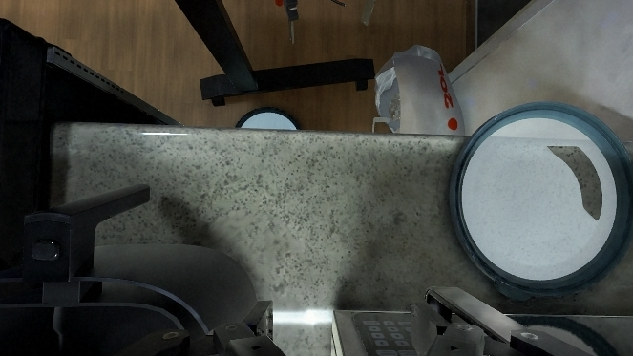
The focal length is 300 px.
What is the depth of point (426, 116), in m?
1.007
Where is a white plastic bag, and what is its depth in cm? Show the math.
Pixel: (430, 107)
Edge pixels: (374, 87), (453, 90)
Size in pixels = sqrt((453 - 374)**2 + (90 - 87)**2) = 79 px
True size ~ 27.0 cm
Distance = focal length * true size / size in pixels = 300 * 27.0 / 79 = 102.5 cm
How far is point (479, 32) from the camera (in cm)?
131.6
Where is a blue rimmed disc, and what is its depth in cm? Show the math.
Pixel: (566, 253)
Edge pixels: (501, 112), (589, 287)
Size in pixels = sqrt((589 - 501)**2 + (287 - 112)**2) = 196 px
True size ~ 26.1 cm
Distance = focal length * true size / size in pixels = 300 * 26.1 / 196 = 39.9 cm
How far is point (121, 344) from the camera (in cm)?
35.2
